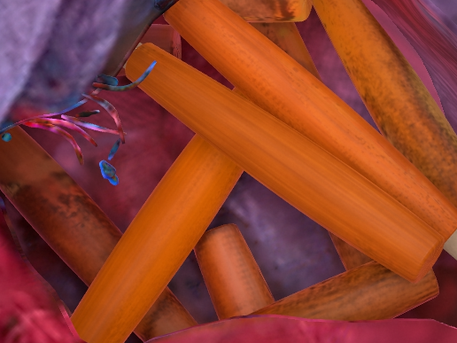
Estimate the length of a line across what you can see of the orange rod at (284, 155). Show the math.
True size ≈ 2.7 cm
Edges: (264, 185), (300, 133)
Apparent size = √((300 - 264)² + (185 - 133)²) = 63 px
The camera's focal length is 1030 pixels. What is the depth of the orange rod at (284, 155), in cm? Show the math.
Distance = focal length · true size / apparent size = 1030 · 2.7 / 63 = 44.1 cm
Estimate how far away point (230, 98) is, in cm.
45.7
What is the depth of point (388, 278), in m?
0.44
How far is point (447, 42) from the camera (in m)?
0.43
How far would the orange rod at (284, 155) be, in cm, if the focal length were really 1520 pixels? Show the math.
Distance = focal length · true size / apparent size = 1520 · 2.7 / 63 = 65.1 cm
